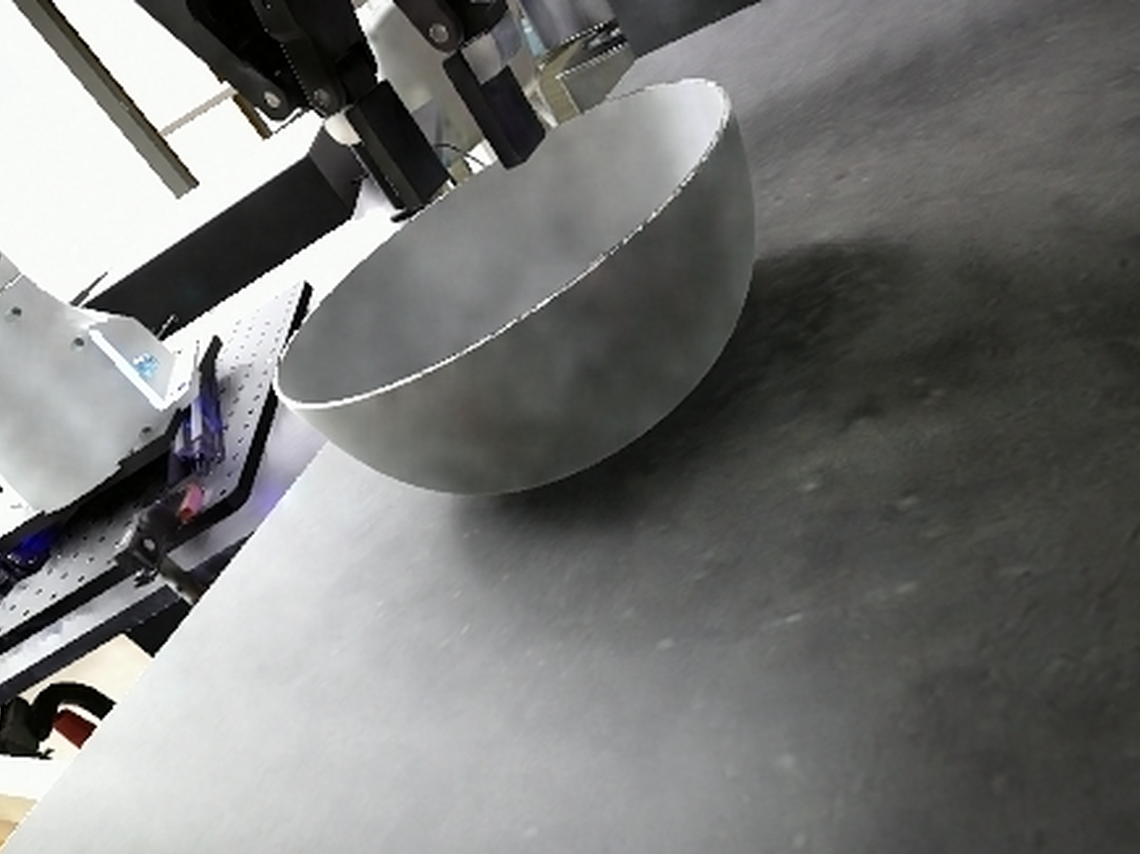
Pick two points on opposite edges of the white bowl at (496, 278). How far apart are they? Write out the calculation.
Physical span ≈ 14.0 cm
Edges: (340, 449), (749, 177)
Span in the image = √((749 − 340)² + (449 − 177)²) = 491 px
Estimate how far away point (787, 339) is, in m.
0.305
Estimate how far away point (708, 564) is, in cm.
24.5
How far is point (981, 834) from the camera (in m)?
0.159
